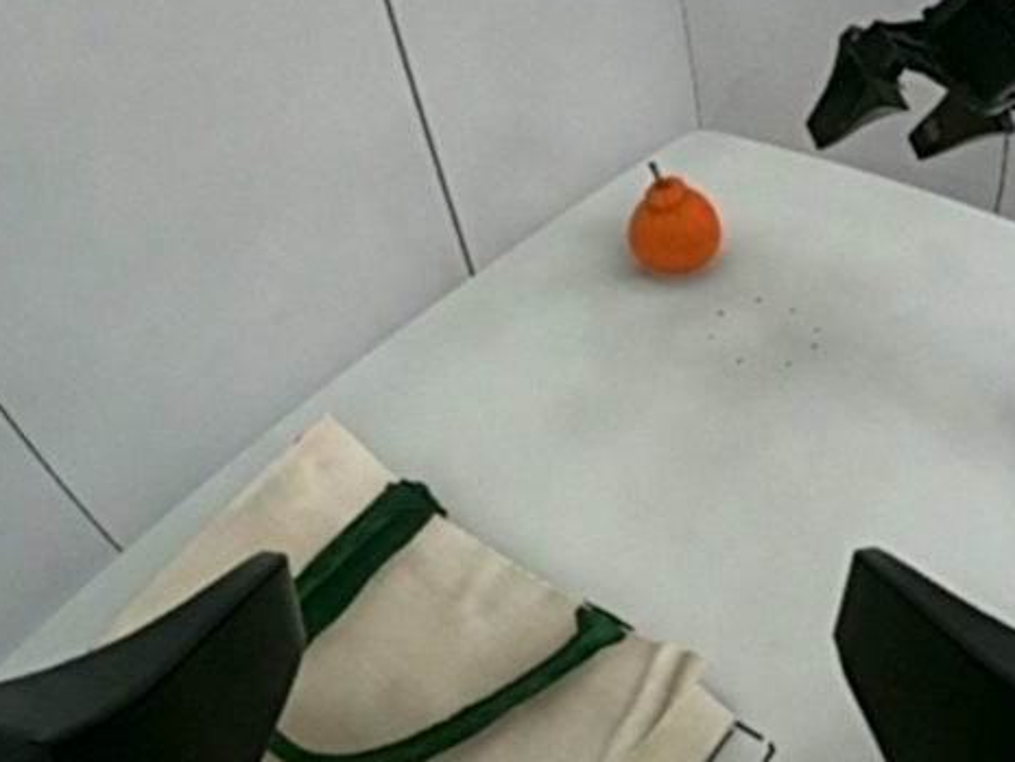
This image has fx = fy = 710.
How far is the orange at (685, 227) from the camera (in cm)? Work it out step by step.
Real span ~ 7.8 cm
Edge pixels: (633, 209), (720, 240)
Apparent span = sqrt((720 - 633)**2 + (240 - 209)**2) = 92 px
Distance = focal length * real span / apparent span = 710 * 7.8 / 92 = 60.2 cm
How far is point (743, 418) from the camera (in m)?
0.48
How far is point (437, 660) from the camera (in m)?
0.36
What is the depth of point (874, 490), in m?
0.42
